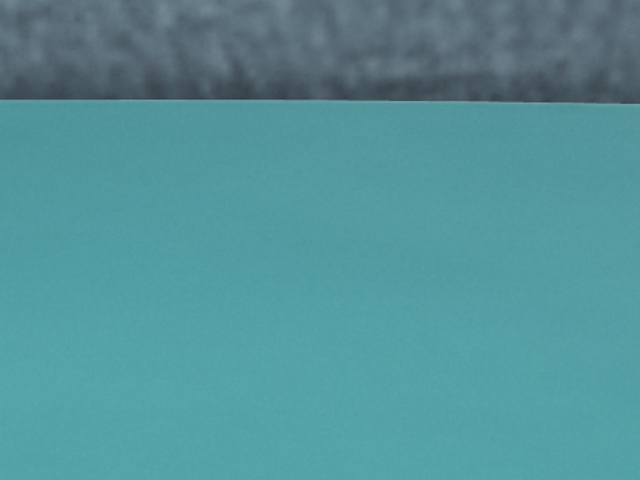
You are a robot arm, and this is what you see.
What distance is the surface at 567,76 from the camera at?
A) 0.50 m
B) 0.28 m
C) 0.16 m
C
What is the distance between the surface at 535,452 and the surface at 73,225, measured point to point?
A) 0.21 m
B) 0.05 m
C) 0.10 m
B
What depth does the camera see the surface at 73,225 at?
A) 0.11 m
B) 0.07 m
A
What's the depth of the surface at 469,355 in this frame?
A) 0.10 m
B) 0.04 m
A
